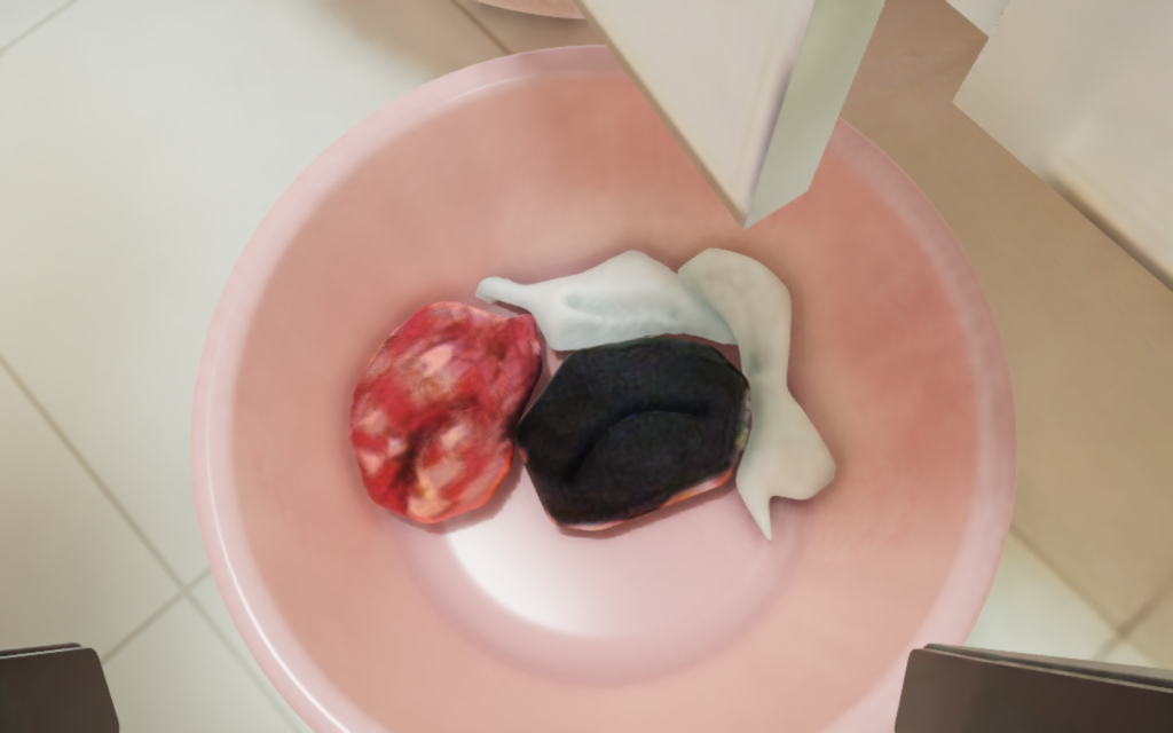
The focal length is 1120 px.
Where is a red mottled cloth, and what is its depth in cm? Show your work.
Pixel: (418, 462)
Opposite edges: (404, 515), (472, 304)
Apparent size = √((472 - 404)² + (515 - 304)²) = 222 px
Real size ≈ 10.2 cm
Depth = focal length · real size / apparent size = 1120 · 10.2 / 222 = 51.5 cm
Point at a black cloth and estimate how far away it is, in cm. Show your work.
Pixel: (622, 459)
Opposite edges: (524, 464), (747, 381)
Apparent size = √((747 - 524)² + (464 - 381)²) = 238 px
Real size ≈ 11.0 cm
Depth = focal length · real size / apparent size = 1120 · 11.0 / 238 = 51.8 cm
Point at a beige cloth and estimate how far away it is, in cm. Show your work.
Pixel: (794, 446)
Opposite edges: (724, 249), (792, 498)
Apparent size = √((792 - 724)² + (498 - 249)²) = 258 px
Real size ≈ 11.8 cm
Depth = focal length · real size / apparent size = 1120 · 11.8 / 258 = 51.2 cm
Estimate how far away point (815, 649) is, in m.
0.445
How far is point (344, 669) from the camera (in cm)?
40.9
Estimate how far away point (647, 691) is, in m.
0.483
